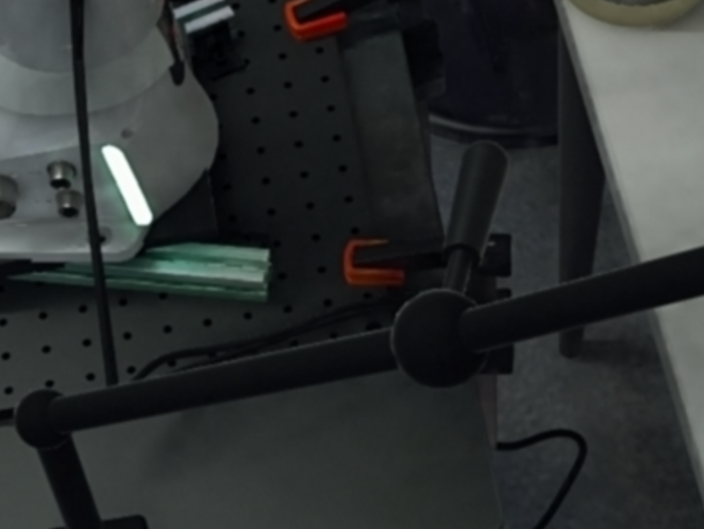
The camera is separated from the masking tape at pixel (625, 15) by 1.56 meters.
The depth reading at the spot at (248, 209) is 1.38 meters.
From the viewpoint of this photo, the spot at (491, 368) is 1.42 meters away.
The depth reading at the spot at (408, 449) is 1.29 meters.
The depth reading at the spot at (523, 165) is 2.41 meters.
